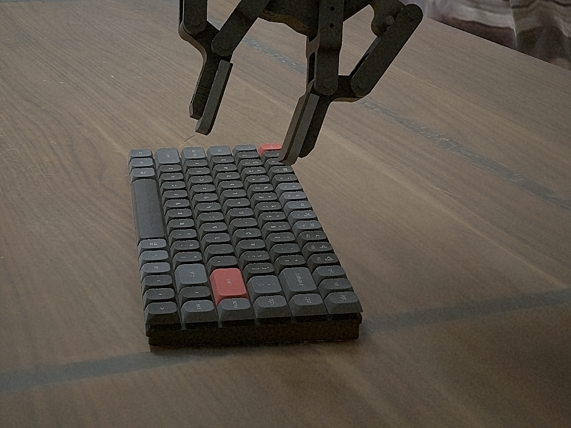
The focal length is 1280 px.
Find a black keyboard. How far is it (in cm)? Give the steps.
Position in the image: (271, 279)
Edges: (136, 248), (328, 240)
Span in the image = sqrt((328 - 136)**2 + (248 - 240)**2) = 192 px
Real span ~ 11.4 cm
Depth = focal length * real span / span in the image = 1280 * 11.4 / 192 = 76.0 cm
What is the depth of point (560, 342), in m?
0.69
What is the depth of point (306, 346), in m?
0.67
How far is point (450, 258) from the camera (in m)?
0.80
